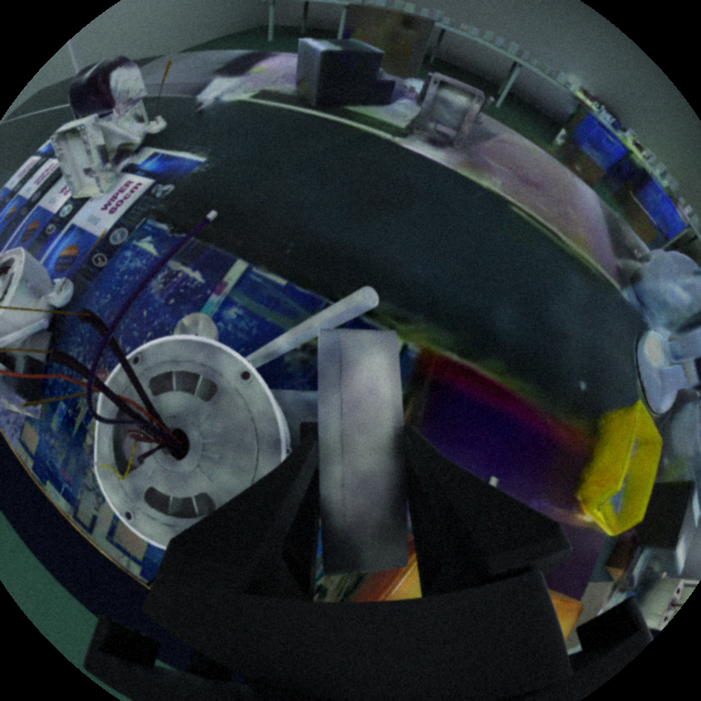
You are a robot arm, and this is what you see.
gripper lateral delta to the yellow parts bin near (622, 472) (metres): 0.328 to the right
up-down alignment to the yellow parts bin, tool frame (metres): 0.148 down
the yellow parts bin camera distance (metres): 0.219
